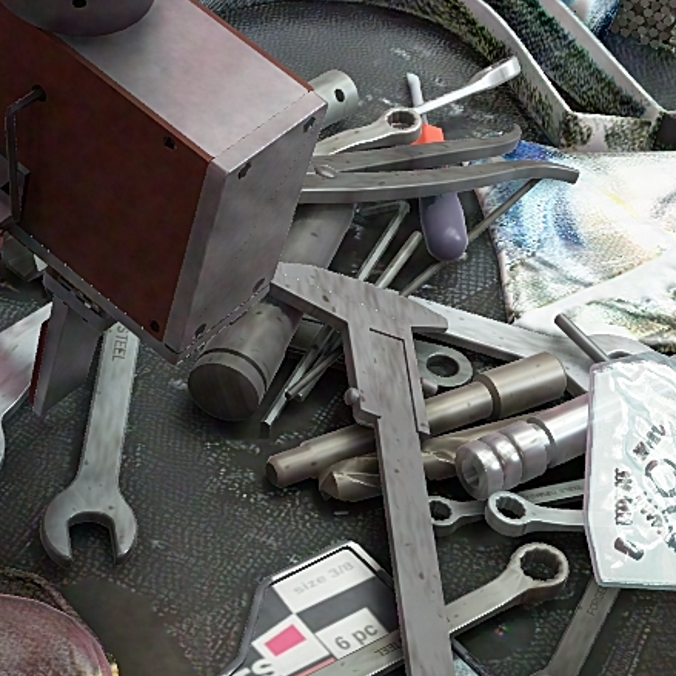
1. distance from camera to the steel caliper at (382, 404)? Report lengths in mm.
657 mm.
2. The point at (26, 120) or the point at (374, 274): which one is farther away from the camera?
The point at (374, 274).
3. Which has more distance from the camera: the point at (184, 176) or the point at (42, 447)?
The point at (42, 447).
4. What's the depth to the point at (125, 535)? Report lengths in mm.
614 mm.
